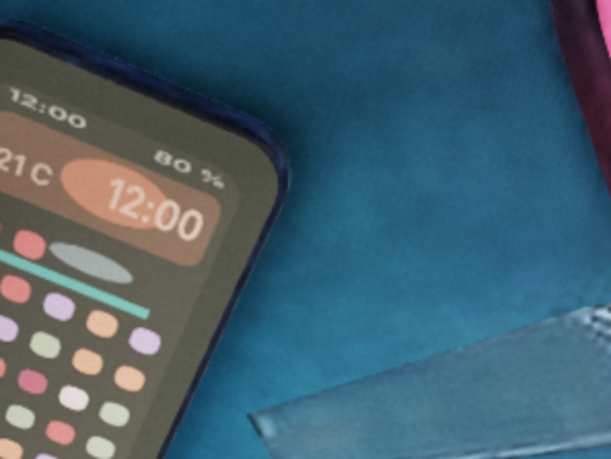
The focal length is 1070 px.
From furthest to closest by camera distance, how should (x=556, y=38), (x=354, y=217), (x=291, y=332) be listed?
(x=291, y=332), (x=354, y=217), (x=556, y=38)

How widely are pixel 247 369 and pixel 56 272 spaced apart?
0.059 m

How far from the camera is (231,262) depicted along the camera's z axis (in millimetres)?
265

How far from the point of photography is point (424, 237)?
0.265 metres

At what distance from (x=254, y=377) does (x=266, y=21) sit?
102mm

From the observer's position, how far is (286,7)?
0.240 metres

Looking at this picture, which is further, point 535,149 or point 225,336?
point 225,336

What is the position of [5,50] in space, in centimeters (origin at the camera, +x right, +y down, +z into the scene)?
(-6.8, -4.1, 24.3)

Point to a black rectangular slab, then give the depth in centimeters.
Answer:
(91,182), 25.8 centimeters

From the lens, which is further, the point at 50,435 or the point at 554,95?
the point at 50,435

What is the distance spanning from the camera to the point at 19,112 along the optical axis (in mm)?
251

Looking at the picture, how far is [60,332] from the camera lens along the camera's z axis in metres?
0.283

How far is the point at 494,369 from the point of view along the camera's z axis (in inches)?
11.13

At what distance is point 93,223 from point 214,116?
4.4 cm

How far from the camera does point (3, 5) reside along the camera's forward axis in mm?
248

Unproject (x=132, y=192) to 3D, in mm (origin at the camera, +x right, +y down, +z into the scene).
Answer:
(-42, -9, 258)

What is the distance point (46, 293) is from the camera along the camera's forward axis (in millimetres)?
277

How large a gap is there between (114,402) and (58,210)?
0.060 m
